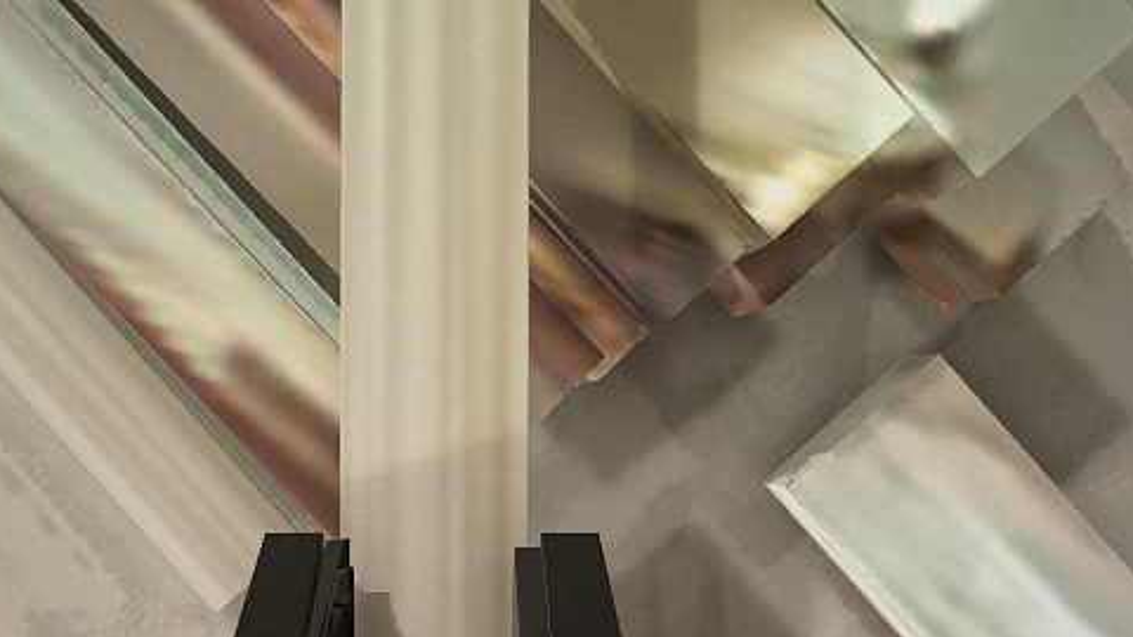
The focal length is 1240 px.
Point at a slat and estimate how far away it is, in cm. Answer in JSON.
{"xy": [270, 385], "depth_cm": 18.5}
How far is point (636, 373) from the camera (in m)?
0.254
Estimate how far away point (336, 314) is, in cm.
22.5
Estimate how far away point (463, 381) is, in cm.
14.5
